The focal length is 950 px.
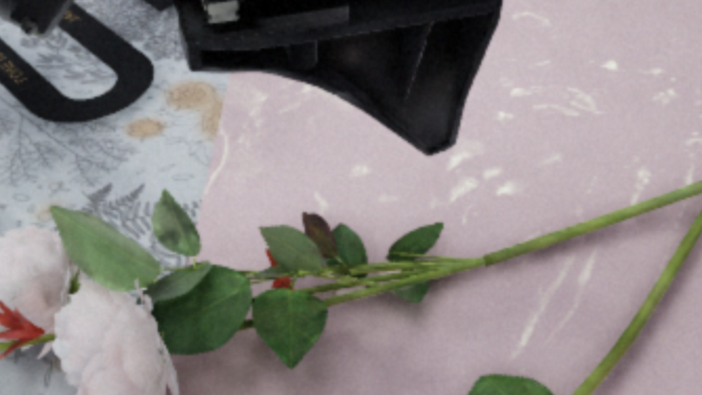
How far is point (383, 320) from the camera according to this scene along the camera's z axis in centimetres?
42.9

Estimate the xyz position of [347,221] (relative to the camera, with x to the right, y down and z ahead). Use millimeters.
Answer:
(-2, 12, 479)

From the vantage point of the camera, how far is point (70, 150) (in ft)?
1.79

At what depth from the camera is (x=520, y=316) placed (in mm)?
425

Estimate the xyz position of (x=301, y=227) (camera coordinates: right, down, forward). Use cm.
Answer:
(-2.5, 1.5, 47.8)

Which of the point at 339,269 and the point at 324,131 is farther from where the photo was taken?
the point at 324,131

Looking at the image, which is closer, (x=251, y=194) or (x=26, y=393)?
(x=26, y=393)

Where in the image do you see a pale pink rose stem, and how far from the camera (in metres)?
[192,318], 0.388 metres

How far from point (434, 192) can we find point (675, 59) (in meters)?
0.18

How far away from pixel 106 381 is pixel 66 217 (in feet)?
0.23

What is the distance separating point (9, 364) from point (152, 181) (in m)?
0.13

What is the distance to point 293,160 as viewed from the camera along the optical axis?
0.52 meters

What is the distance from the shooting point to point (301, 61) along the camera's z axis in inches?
11.82

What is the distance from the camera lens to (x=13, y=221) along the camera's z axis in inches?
19.74

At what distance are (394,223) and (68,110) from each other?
0.23m

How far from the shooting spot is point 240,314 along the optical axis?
386 millimetres

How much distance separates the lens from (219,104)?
0.57m

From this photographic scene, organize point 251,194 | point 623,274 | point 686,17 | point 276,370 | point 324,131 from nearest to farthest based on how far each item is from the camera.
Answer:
point 276,370, point 623,274, point 251,194, point 324,131, point 686,17
